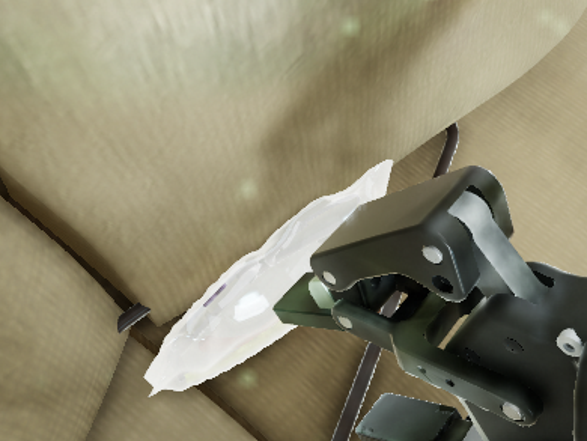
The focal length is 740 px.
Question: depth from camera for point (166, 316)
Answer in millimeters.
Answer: 357

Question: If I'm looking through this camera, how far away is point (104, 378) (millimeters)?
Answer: 328

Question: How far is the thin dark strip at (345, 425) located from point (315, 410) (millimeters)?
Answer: 26

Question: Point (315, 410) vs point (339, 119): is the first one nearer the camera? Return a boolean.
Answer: False

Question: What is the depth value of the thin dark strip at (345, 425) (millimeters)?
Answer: 344

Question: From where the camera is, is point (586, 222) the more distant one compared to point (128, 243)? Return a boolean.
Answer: True

